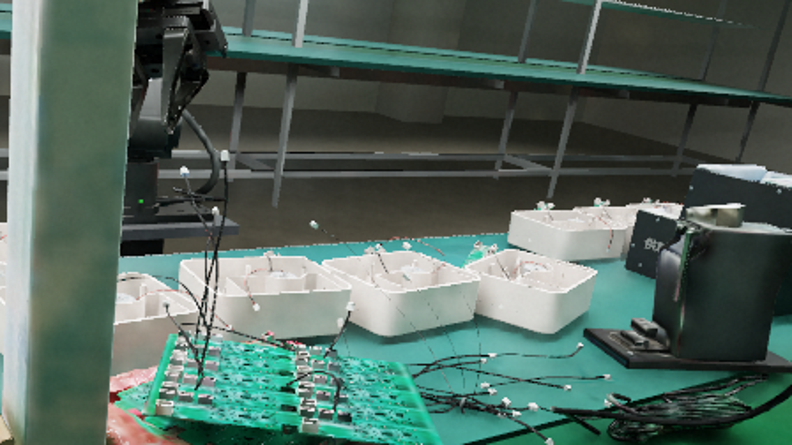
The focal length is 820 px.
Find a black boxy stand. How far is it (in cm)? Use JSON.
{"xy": [700, 329], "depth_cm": 69.5}
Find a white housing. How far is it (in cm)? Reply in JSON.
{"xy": [575, 233], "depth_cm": 99.4}
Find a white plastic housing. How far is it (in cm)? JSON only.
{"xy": [547, 309], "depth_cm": 72.8}
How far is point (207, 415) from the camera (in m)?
0.404
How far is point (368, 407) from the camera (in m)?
0.443
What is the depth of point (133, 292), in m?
0.652
